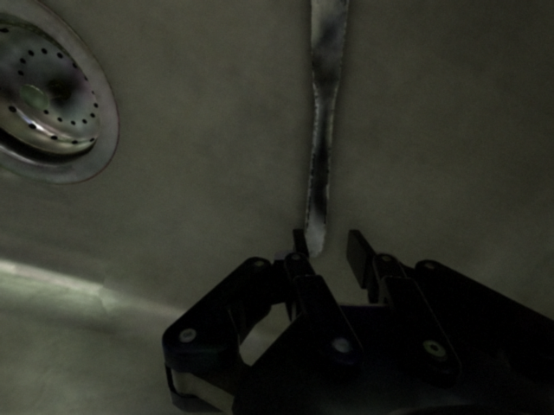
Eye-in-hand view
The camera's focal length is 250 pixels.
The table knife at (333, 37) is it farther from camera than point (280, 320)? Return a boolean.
False
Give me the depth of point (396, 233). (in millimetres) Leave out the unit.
183
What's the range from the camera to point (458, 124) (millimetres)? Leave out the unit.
144
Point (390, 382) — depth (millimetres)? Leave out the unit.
66
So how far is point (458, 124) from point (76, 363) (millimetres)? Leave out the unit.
279
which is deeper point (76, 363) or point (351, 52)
point (76, 363)
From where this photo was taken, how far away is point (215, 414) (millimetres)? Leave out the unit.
167
